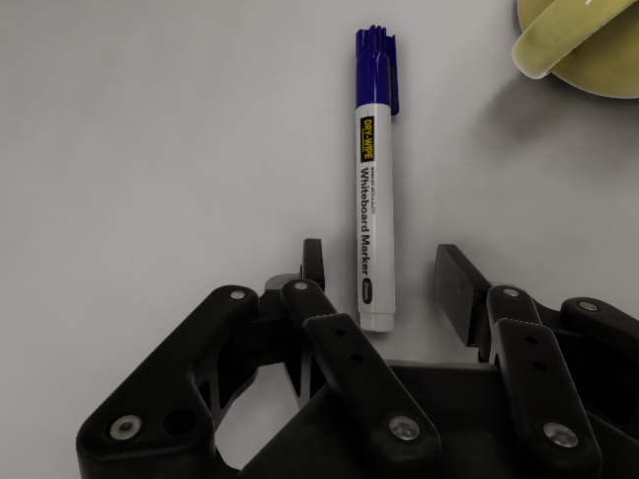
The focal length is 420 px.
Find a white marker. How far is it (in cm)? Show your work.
Position in the image: (376, 137)
Edge pixels: (374, 103), (376, 331)
Size in pixels = √((376 − 374)² + (331 − 103)²) = 228 px
True size ≈ 9.3 cm
Depth = focal length × true size ÷ size in pixels = 420 × 9.3 ÷ 228 = 17.1 cm
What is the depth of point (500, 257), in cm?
17.8
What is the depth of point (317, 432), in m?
0.076
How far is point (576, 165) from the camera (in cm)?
18.6
